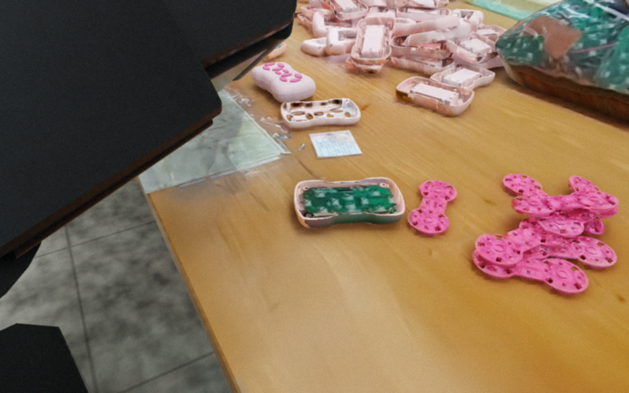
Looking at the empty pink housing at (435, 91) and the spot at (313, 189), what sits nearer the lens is the spot at (313, 189).
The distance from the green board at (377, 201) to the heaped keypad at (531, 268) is 122 mm.
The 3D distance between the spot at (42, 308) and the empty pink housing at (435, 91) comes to 1216 mm.
